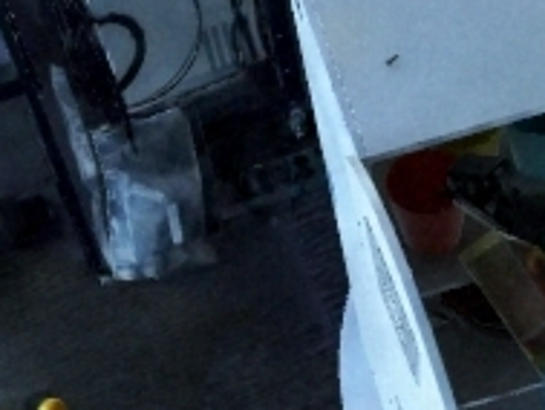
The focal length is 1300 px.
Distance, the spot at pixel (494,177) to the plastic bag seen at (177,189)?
approx 1.92 meters

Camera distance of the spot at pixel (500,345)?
Around 1.47 meters.

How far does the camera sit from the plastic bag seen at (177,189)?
Somewhere near 2.98 meters.

